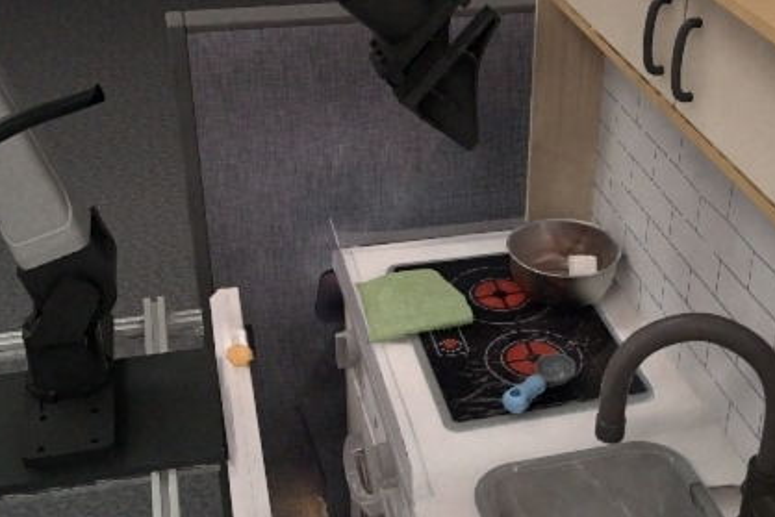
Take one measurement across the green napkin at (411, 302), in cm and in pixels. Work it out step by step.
Actual span ≈ 9.6 cm
Edges: (365, 312), (459, 292)
Span in the image = √((459 - 365)² + (312 - 292)²) = 96 px
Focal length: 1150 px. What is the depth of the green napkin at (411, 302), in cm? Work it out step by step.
Distance = focal length · actual span / span in the image = 1150 · 9.6 / 96 = 115.0 cm
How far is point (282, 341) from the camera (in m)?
1.39
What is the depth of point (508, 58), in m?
1.29
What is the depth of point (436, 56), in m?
0.89
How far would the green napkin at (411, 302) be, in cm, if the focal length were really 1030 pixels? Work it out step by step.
Distance = focal length · actual span / span in the image = 1030 · 9.6 / 96 = 103.0 cm
